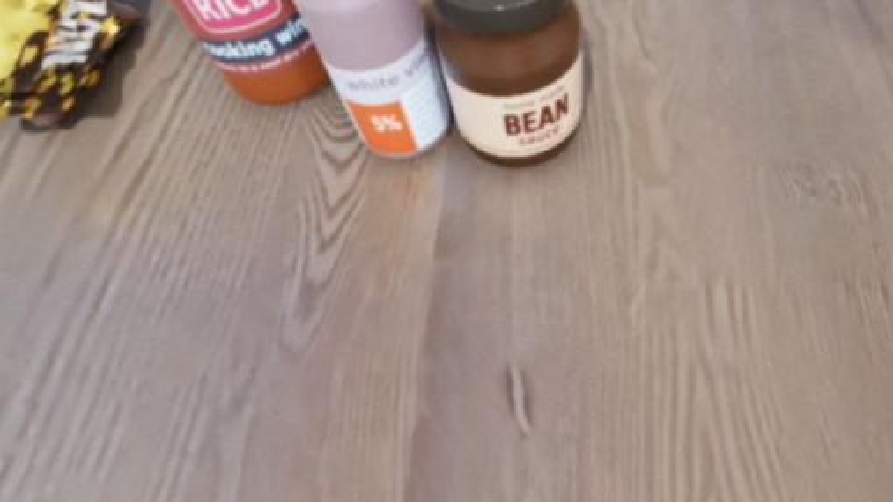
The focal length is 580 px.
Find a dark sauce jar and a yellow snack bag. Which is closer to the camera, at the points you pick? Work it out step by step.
Dark sauce jar: at (531, 69), depth: about 22.1 cm
Yellow snack bag: at (41, 60), depth: about 28.6 cm
Comparison: 22.1 < 28.6
Answer: dark sauce jar
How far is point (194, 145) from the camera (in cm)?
30.7
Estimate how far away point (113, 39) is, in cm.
33.4
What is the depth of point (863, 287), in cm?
22.7
